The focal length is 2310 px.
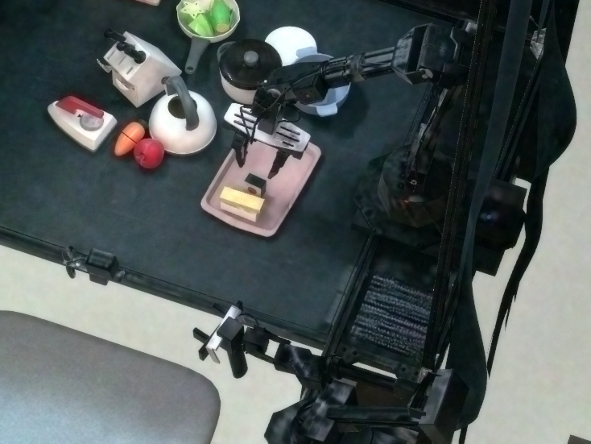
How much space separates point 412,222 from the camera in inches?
159.68

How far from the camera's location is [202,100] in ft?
13.67

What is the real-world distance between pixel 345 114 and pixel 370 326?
0.45 metres

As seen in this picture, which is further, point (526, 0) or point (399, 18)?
point (399, 18)

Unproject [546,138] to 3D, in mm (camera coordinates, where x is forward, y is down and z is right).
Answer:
(3936, -143, 428)

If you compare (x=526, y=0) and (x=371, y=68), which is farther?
(x=371, y=68)

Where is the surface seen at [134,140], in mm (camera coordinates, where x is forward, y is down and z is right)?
(4156, -146, -290)

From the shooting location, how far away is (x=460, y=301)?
3.61m

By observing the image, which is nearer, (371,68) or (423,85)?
(371,68)

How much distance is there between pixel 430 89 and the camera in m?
4.25

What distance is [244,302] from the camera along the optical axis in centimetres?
401.7

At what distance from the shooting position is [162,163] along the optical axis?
4.17 m

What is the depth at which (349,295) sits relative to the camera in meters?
4.01

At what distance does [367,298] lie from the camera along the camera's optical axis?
158.69 inches

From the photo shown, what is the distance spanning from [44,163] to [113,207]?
0.512ft

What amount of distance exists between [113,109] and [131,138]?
9.7cm

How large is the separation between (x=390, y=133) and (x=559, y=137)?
0.43 meters

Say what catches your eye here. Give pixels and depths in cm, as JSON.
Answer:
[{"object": "white kitchenware", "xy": [169, 118], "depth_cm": 413.7}, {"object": "yellow toy omelette sushi", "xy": [254, 208], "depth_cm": 408.0}]
